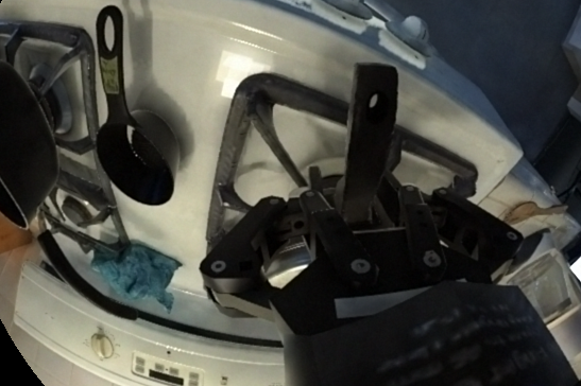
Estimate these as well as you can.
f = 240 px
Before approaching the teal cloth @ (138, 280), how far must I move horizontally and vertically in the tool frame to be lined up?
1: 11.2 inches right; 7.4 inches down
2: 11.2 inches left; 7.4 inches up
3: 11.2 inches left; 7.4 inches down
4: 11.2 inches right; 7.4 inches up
3
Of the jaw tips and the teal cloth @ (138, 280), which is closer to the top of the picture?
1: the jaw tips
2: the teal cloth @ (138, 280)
1
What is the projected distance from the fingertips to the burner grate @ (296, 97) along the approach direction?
0.6 inches.
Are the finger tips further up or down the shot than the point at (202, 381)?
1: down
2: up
2
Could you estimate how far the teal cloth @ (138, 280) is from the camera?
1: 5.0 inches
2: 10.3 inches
2
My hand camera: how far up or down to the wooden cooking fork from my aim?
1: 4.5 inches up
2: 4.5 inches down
2
